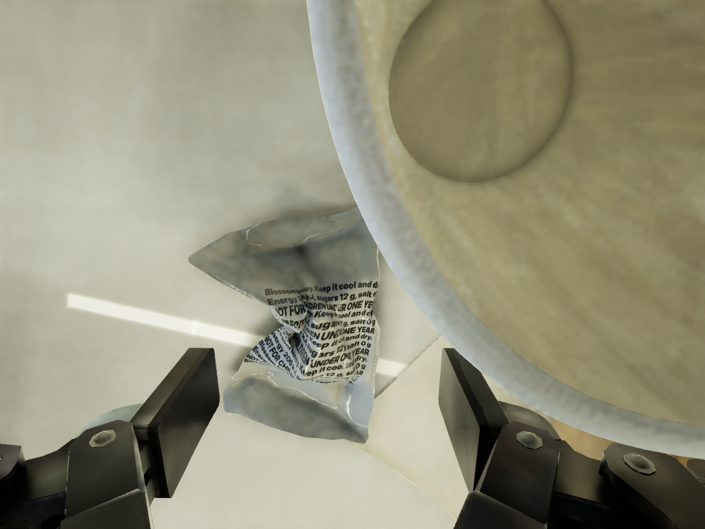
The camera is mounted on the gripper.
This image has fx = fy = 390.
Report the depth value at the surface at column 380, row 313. 16.0 centimeters.
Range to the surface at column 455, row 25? 12.0 centimeters.
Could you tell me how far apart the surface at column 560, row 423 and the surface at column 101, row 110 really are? 21.4 centimeters.
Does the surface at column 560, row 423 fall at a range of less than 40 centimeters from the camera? Yes.
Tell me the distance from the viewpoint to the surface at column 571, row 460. 8.2 centimeters.
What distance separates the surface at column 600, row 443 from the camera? 13.6 centimeters.
